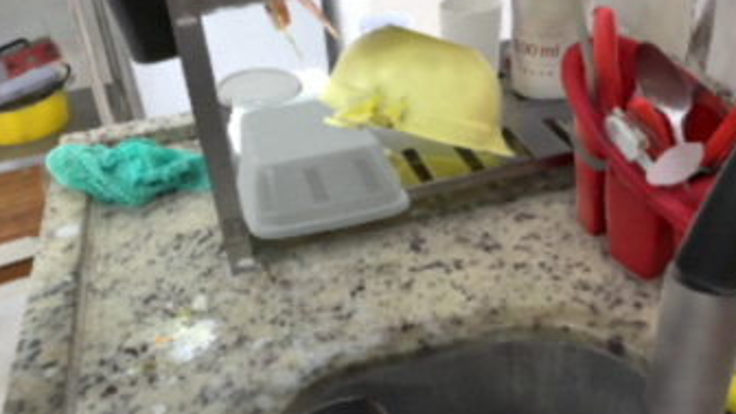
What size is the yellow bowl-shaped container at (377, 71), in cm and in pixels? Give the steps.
True size ≈ 15.2 cm
Edge pixels: (333, 70), (503, 99)
Size in pixels = √((503 - 333)² + (99 - 70)²) = 172 px
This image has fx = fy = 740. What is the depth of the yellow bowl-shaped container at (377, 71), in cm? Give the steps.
Distance = focal length · true size / size in pixels = 740 · 15.2 / 172 = 65.4 cm
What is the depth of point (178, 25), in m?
0.503
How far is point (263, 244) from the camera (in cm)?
63.2
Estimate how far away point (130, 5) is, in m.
0.589
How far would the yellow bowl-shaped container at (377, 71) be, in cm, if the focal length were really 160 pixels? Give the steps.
Distance = focal length · true size / size in pixels = 160 · 15.2 / 172 = 14.1 cm
